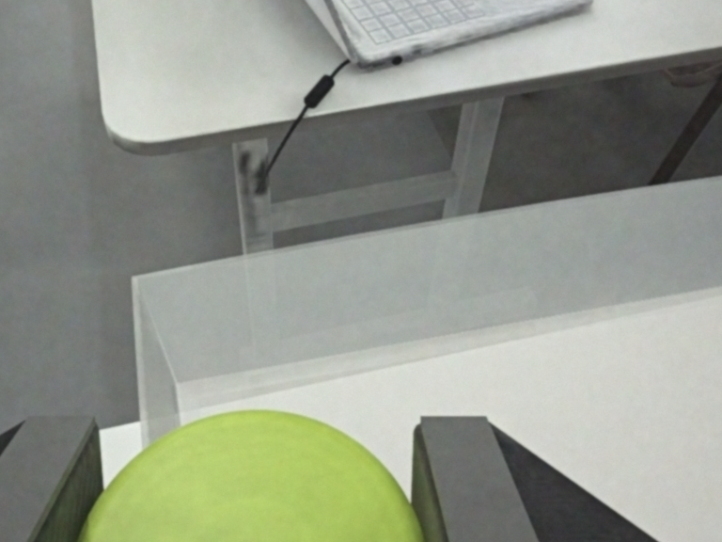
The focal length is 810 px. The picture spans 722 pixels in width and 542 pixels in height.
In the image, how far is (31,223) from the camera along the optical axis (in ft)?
4.774

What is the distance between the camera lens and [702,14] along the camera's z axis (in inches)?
30.13

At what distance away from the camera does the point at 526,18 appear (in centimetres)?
73.0

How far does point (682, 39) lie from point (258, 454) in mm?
765

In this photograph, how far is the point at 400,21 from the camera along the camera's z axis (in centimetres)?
71.9

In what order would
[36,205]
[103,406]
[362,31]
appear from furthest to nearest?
[36,205], [103,406], [362,31]

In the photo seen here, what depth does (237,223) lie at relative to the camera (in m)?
1.478

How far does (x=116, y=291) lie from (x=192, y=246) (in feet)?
0.513

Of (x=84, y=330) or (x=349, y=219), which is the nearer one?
(x=84, y=330)

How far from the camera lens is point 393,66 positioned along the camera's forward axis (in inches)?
27.58

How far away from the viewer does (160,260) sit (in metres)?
1.417

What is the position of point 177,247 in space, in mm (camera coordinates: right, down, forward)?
(-328, -43, 1437)

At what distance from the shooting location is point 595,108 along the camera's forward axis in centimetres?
171.7

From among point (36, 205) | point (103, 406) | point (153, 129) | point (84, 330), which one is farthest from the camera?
point (36, 205)

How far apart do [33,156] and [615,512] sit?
65.16 inches

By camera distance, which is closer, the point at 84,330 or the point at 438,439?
the point at 438,439

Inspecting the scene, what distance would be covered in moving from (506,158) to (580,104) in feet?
0.794

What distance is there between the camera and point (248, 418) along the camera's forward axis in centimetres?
7.3

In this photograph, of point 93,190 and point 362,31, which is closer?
point 362,31

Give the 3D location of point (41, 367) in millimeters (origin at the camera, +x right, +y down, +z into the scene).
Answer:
(-506, 153, 1274)

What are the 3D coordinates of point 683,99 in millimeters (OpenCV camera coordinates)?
(681, -363, 1747)

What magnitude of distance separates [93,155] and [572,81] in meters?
1.111

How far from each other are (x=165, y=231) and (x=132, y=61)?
79.1cm
